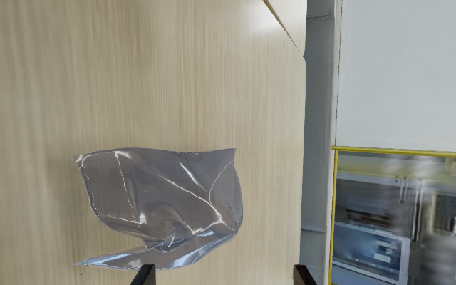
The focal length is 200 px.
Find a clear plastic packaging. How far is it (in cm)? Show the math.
Location: (171, 204)
Edge pixels: (158, 149), (158, 271)
Apparent size = 271 - 149 = 122 px
Physical size: about 9.2 cm
Distance = focal length * physical size / apparent size = 200 * 9.2 / 122 = 15.1 cm
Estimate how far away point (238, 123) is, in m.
0.32
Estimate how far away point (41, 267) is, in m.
0.12
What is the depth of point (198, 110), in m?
0.23
